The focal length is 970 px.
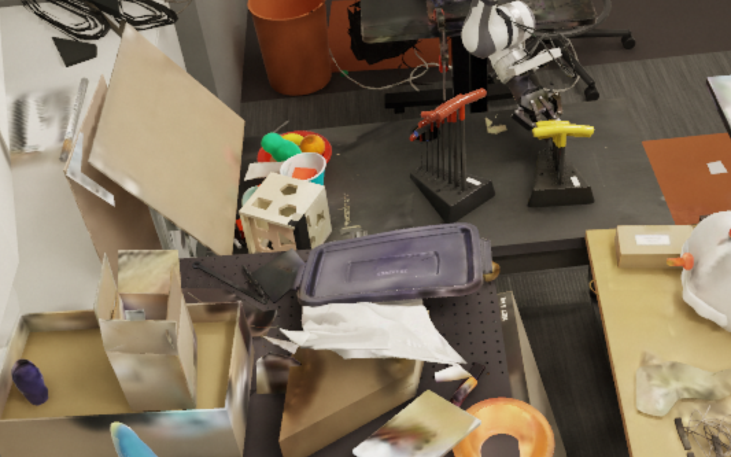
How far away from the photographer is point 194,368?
1.724 m

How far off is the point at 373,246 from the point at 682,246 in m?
0.647

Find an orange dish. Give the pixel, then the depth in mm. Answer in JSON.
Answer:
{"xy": [505, 416], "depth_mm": 1709}

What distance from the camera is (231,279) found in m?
2.050

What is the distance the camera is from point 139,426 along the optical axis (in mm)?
1654

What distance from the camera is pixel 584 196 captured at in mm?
2221

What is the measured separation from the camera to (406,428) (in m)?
1.666

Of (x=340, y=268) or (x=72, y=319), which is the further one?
(x=340, y=268)

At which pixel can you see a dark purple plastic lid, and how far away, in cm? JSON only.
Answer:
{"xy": [461, 264], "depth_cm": 191.6}

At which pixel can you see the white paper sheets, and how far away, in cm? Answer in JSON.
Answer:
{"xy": [414, 331], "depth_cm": 174.1}

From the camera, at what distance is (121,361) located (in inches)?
63.07

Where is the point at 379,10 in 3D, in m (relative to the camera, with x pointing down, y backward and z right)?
(-0.586, -2.592, 0.037)

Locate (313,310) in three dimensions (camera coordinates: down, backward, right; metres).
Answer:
(0.155, -1.825, -0.098)

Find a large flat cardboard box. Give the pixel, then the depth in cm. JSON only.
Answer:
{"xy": [170, 131], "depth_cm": 221.5}

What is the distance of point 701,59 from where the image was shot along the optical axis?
3.861 meters

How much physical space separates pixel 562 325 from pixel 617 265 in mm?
918

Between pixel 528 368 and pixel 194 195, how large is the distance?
0.831 metres

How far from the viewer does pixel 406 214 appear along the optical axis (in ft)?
7.430

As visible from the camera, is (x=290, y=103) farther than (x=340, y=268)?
Yes

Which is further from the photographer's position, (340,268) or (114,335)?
(340,268)

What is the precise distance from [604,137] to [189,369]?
1245 mm
